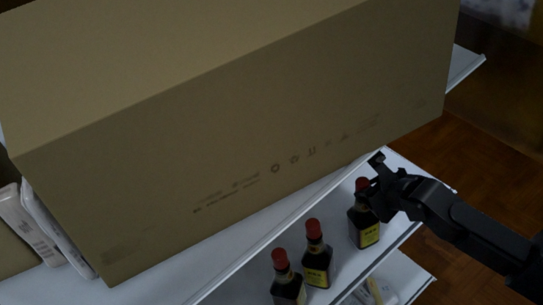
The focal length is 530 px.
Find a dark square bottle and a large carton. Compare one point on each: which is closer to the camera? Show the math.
Dark square bottle: pixel (316, 256), depth ≈ 108.3 cm
Large carton: pixel (250, 48), depth ≈ 61.1 cm
Compare the depths: 61.1 < 108.3
Closer to the camera: large carton
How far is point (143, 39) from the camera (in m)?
0.650
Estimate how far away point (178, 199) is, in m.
0.710
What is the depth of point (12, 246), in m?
0.758
